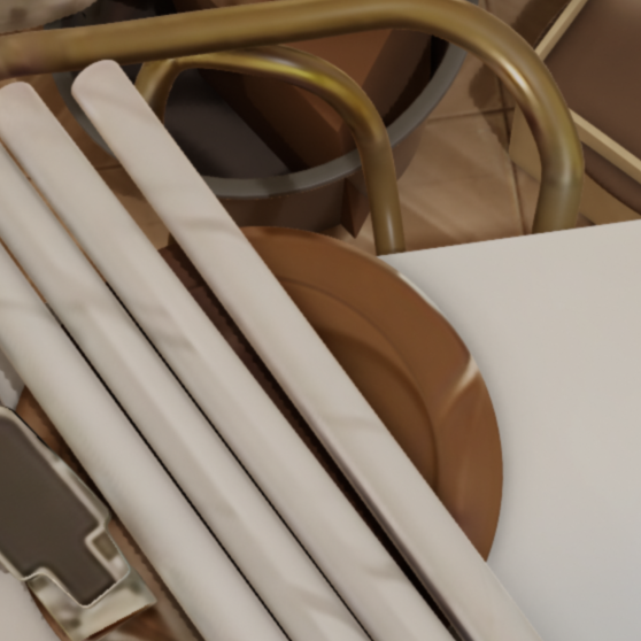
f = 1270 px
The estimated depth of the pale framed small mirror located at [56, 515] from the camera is 773 mm.
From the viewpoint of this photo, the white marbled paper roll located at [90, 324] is 789 mm away.
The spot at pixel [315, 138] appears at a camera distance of 1486 mm.
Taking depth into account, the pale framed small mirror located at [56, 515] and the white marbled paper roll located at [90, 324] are 119 mm apart.
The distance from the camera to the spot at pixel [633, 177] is 1466 mm.
